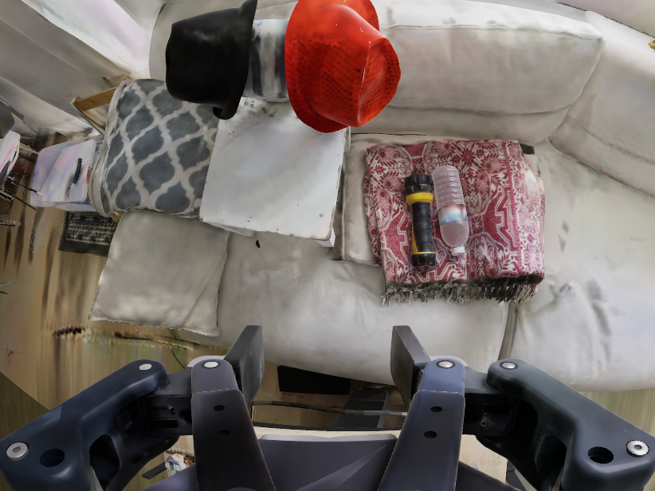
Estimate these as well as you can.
Between the spot at (419, 394) and the black hat at pixel (213, 60), the one closer to the camera is the spot at (419, 394).
The estimated depth of the spot at (363, 139) from the camera is 877 millimeters.
Along the camera's viewing axis, the wooden chair at pixel (84, 104) is 904 millimeters out.
Of the red patterned cloth at pixel (497, 229) and the beige cushion at pixel (187, 263), the one sitting further away is the beige cushion.
Seen from the camera, the red hat at pixel (345, 86) lies at a depth of 439 millimeters.
